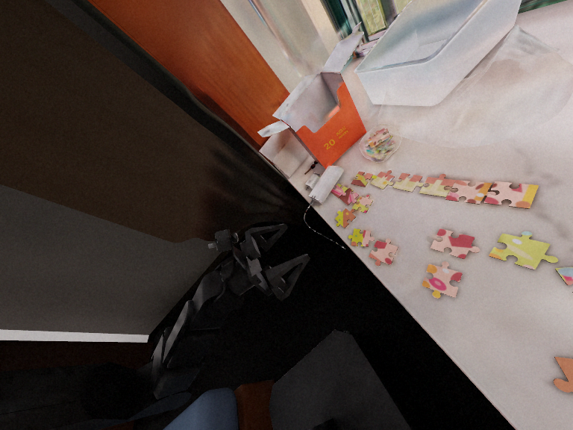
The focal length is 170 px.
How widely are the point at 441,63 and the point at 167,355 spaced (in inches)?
34.34

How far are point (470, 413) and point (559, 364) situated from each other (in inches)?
30.90

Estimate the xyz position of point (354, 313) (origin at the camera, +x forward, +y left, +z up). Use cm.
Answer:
(105.2, -41.5, -60.2)

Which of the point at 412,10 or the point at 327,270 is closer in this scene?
the point at 412,10

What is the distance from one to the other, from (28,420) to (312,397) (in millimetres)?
902

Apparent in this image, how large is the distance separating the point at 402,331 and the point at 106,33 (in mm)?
2576

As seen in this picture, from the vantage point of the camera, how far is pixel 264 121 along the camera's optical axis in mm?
914

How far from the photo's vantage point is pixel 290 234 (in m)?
1.785

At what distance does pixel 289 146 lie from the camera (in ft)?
2.559

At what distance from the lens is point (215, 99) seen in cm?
79.7

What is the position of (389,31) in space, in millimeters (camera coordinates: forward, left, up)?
(596, -356, 631)

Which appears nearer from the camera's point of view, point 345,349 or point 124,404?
point 124,404

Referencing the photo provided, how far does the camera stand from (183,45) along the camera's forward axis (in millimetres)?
675

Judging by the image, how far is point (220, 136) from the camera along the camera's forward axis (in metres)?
1.715

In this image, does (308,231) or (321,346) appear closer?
(321,346)

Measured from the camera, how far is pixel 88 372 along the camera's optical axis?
0.320m

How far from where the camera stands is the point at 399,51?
0.637 m
